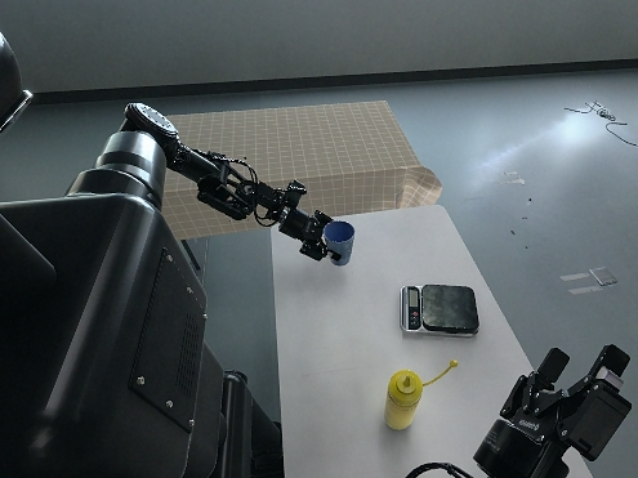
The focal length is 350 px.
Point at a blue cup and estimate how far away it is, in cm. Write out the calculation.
Location: (333, 232)
Endpoints: (338, 220), (338, 266)
Span in the image = 266 - 220 = 46 px
True span ≈ 12.3 cm
Depth = focal length · true span / span in the image = 350 · 12.3 / 46 = 93.6 cm
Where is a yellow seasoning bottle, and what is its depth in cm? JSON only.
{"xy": [397, 412], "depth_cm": 66.2}
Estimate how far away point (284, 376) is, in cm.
81.0
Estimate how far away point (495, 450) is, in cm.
32.8
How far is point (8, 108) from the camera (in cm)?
19.2
